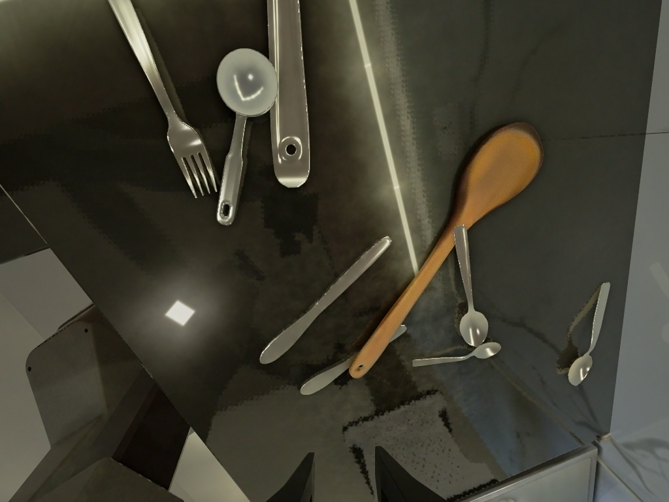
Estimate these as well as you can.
> Let me know the depth of the point at x=504, y=444.
Depth: 0.416 m.
> What's the camera depth reading for the silver fork at x=191, y=144?
Somewhere near 0.207 m.
> Give me the depth of the silver ladle at x=287, y=170.
Depth: 0.225 m.
> am i right that the wooden utensil at x=513, y=146 is further from camera than the silver measuring spoon at x=258, y=80
(yes/no)
yes
